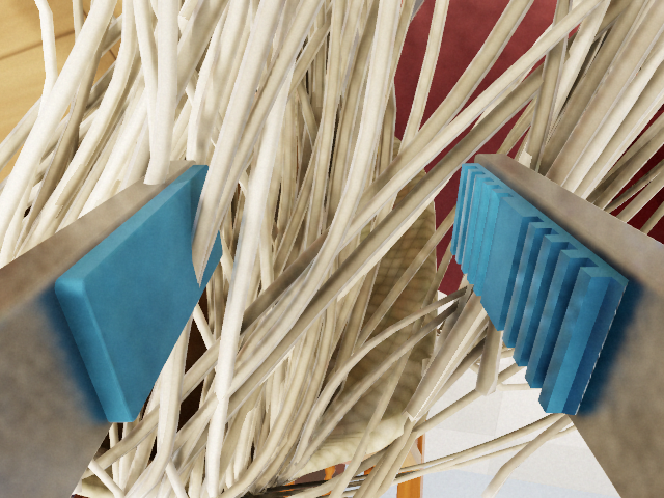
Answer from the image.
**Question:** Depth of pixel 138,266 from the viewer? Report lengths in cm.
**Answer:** 5.1

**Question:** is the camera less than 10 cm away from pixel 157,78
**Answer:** yes

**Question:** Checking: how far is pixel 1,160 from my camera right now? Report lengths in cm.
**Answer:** 13.0

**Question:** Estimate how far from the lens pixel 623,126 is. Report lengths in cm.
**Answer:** 8.1

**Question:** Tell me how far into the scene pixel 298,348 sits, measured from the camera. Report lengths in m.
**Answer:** 0.116

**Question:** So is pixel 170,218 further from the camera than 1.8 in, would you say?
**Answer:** yes

